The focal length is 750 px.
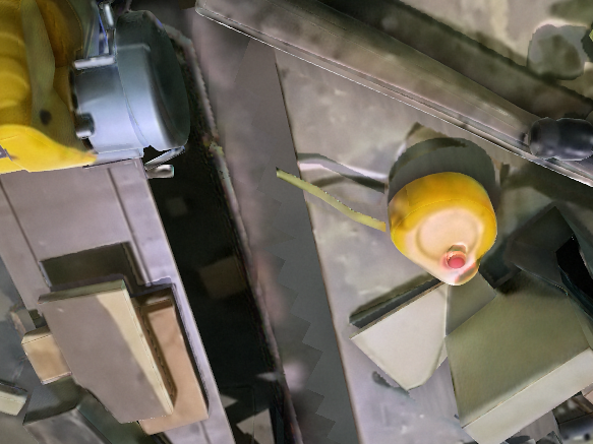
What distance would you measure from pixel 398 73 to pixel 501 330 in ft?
0.56

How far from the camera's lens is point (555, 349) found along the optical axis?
0.41m

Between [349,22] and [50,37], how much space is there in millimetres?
337

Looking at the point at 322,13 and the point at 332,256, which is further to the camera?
the point at 332,256

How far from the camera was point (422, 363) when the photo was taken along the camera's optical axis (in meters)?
0.49

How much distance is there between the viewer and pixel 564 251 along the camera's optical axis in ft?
1.52

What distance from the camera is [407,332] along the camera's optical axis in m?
0.49

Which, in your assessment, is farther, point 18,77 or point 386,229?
point 18,77

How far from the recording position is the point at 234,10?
1.203ft

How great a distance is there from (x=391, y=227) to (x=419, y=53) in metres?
0.10

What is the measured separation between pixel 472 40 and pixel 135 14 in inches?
13.87

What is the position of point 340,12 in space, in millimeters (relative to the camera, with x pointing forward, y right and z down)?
(383, 22, -107)

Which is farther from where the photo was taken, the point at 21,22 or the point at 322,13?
the point at 21,22

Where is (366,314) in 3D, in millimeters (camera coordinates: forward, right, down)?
(497, 46, 61)

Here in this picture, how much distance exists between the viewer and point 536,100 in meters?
0.41

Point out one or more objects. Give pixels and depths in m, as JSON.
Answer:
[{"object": "long bar", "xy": [320, 25], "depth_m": 0.369}, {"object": "pale angular offcut", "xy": [421, 328], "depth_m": 0.487}, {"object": "brown board", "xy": [101, 347], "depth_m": 0.829}, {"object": "black angular container", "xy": [565, 238], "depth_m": 0.407}, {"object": "yellow tape measure", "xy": [437, 216], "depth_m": 0.420}]

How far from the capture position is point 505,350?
0.44 m

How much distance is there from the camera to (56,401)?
0.87 meters
